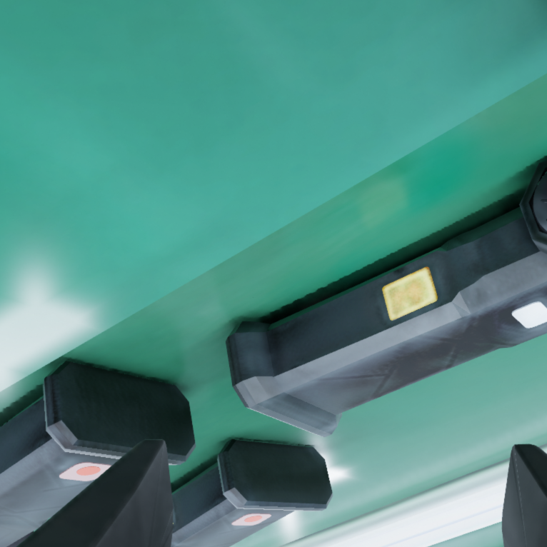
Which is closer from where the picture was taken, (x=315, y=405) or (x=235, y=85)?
(x=235, y=85)

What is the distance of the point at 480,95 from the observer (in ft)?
0.704

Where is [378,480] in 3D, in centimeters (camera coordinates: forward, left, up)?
(54.3, -6.5, -12.9)

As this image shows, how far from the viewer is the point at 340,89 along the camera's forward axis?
0.204 m

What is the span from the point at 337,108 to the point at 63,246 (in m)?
0.083

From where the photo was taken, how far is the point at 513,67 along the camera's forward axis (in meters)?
0.208

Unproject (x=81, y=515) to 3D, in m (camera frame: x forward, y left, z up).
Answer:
(0.087, 0.019, -0.024)

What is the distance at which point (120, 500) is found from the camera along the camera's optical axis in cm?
9.1

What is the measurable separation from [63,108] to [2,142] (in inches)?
0.69

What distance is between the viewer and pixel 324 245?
295 millimetres

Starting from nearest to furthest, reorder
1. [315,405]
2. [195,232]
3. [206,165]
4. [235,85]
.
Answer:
[235,85]
[206,165]
[195,232]
[315,405]

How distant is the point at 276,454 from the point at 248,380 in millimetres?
142

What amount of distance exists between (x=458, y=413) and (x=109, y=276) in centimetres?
26.4

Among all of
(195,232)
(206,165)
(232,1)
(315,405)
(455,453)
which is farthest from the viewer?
(455,453)

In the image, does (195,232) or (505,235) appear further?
(505,235)

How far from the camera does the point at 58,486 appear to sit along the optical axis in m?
0.355

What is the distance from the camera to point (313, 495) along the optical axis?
0.444 metres

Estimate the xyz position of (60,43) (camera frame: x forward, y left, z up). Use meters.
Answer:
(0.179, 0.043, 0.046)

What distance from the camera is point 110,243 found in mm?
241

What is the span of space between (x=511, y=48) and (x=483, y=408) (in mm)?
296

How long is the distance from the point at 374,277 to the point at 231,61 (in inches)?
5.35

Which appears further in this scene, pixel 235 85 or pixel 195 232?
pixel 195 232

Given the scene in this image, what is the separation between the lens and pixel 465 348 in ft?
1.015
